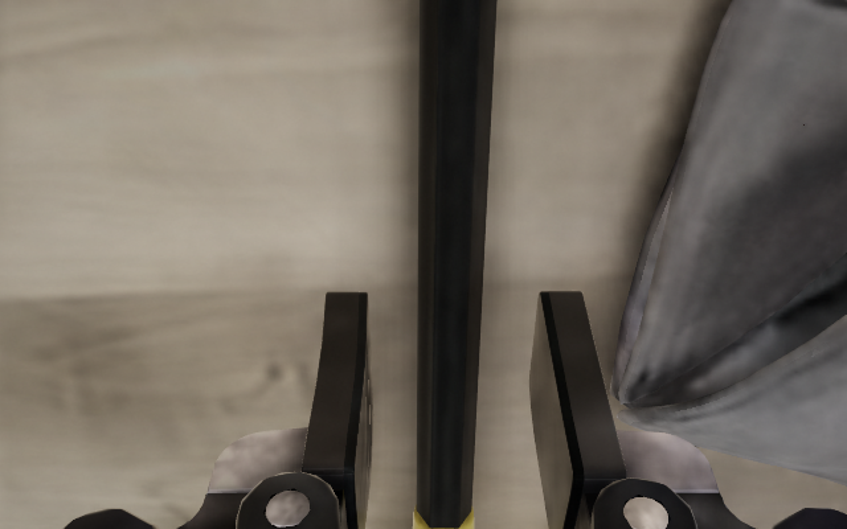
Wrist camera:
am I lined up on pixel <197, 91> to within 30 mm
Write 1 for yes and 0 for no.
0

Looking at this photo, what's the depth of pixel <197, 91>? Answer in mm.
140 mm

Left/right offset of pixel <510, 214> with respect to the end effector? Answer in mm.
Right by 11 mm

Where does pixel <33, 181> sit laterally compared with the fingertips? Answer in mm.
Left by 75 mm

